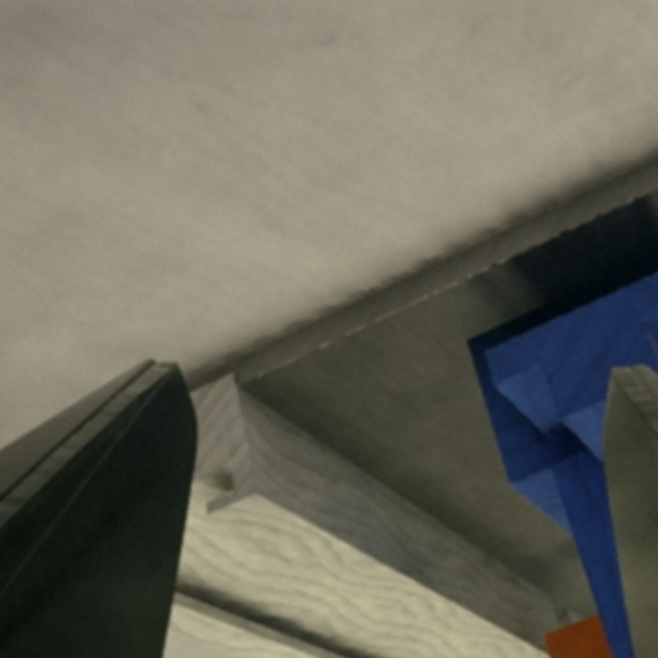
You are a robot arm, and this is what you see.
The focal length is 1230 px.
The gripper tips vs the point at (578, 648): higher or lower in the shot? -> The gripper tips are higher in the shot.
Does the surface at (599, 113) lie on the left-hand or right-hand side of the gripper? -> right
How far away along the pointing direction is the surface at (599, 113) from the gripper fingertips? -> Roughly 8.6 cm ahead of the tips.
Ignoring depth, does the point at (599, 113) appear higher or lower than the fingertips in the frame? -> In the frame, the point at (599, 113) appears higher than the fingertips.
